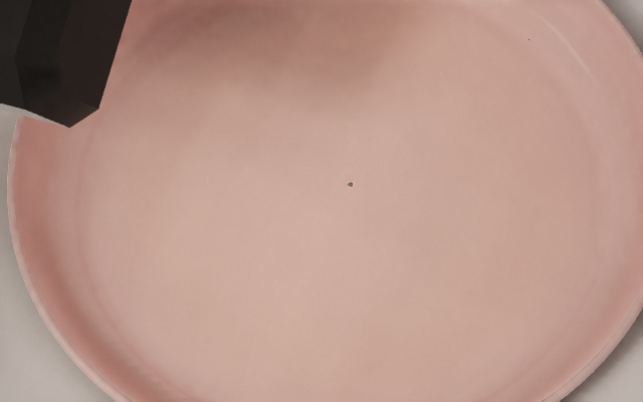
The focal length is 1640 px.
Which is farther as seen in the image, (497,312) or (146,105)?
(146,105)

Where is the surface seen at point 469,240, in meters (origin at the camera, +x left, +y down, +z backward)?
(-0.045, 0.012, -0.503)

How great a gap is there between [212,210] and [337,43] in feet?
0.242

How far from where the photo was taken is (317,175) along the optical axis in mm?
517

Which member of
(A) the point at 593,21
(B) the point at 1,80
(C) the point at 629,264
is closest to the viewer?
(B) the point at 1,80

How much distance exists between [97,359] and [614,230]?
0.160 metres

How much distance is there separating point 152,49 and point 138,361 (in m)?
0.112

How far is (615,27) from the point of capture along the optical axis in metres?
0.515

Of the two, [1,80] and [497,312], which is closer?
[1,80]

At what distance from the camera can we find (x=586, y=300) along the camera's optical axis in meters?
0.488

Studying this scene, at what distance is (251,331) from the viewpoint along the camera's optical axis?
491mm

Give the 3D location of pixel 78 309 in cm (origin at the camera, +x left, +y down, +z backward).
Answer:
(7.2, 3.2, -49.0)

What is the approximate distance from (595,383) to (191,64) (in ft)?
0.550

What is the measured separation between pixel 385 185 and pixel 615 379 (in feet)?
0.305

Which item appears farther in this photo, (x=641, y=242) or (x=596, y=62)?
(x=596, y=62)

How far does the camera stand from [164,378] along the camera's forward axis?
482 mm

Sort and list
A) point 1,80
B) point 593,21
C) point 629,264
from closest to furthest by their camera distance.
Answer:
point 1,80 < point 629,264 < point 593,21

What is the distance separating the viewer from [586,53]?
52.6 cm

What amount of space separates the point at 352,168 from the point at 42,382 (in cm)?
11.6

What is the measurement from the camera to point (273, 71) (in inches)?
21.16

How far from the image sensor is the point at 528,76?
53.2 cm

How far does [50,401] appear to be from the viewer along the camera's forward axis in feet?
1.596

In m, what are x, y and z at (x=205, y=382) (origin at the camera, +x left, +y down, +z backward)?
(0.034, 0.053, -0.482)
